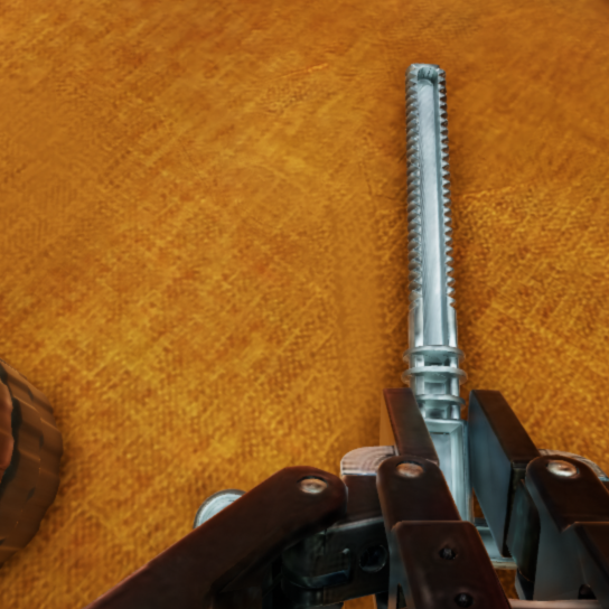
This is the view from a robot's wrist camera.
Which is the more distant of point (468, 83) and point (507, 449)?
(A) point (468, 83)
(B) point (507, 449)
(A) point (468, 83)

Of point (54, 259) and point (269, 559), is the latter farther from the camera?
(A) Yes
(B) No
(B) No

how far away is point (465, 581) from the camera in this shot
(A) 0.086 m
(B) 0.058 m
(A) 0.086 m

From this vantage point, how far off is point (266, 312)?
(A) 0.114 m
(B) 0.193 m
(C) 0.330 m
(B) 0.193 m

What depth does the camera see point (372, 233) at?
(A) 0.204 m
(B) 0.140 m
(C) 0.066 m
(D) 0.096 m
(A) 0.204 m

